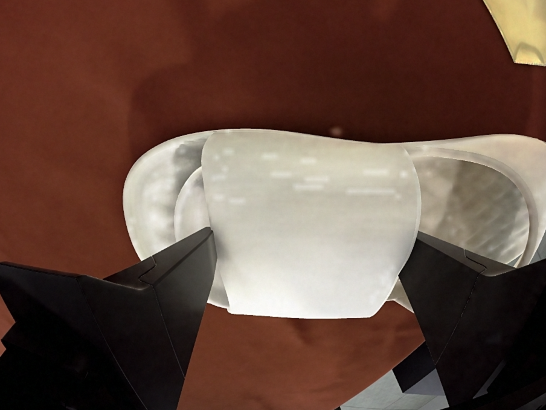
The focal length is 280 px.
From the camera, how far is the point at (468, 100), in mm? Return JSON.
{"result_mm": 139}
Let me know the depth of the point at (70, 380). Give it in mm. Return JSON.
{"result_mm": 36}
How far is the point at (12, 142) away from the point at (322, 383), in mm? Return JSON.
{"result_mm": 325}
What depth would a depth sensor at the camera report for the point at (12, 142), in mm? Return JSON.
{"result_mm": 120}
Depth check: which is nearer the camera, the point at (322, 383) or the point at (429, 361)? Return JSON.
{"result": "point at (322, 383)"}
